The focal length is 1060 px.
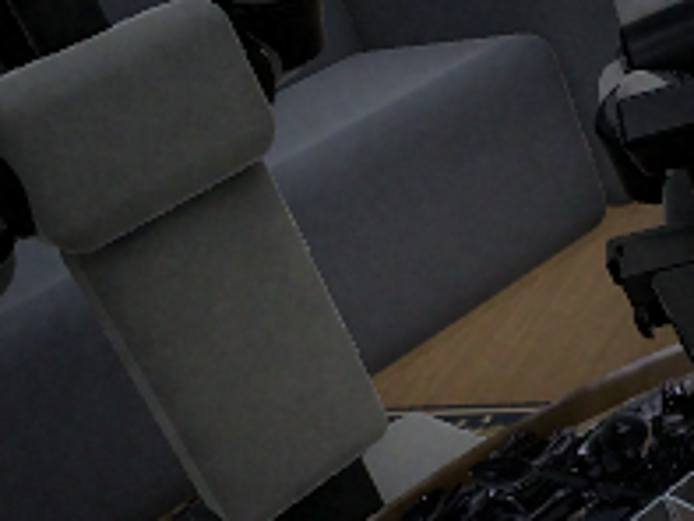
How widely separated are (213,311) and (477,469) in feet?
0.888

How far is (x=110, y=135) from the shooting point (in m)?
0.778

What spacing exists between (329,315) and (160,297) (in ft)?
0.484

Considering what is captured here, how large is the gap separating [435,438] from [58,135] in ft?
1.985

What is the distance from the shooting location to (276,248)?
0.877 m

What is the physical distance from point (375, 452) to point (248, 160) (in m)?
0.508

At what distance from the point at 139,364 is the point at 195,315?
0.190 feet

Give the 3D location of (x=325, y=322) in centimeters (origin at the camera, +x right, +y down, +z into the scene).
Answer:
(-1.7, 5.3, 90.5)

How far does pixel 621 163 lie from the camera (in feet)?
1.806

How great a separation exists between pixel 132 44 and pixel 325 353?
296 mm

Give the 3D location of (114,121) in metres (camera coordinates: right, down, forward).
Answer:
(-0.163, -0.098, 0.778)

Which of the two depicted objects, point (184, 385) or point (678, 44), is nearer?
point (678, 44)

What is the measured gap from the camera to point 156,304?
83.5cm

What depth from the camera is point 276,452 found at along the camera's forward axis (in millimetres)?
894

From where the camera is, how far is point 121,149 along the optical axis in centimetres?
78.2

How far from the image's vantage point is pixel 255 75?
84.0 cm

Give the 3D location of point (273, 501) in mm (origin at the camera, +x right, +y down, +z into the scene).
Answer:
(-61, 203, 897)

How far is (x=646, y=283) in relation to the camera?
1.530 feet

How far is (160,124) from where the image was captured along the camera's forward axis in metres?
0.793
